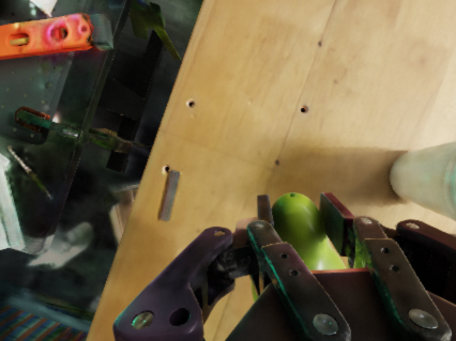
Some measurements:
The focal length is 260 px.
Should the end effector go left or right so it's aligned with the thin stick? Tell me briefly.
Left, I think.
by how far is the orange spirit level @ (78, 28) above or below the gripper axis in the wrist cam image
[cm] Tell me briefly.
That's 15.0 cm up, gripper frame.
If you want to line up with the orange spirit level, is it a left or a right move? Tell me briefly.
Left!
Camera view: the small flat strip @ (173, 184) left or right of the gripper? Tell me briefly.
Left.
Along the gripper's forward direction, how far do the fingertips have left to the thin stick in cm? Tell me briefly.
22.9 cm along the approach axis.
Camera distance of the orange spirit level in cm? Tell me briefly.
36.0 cm or so.
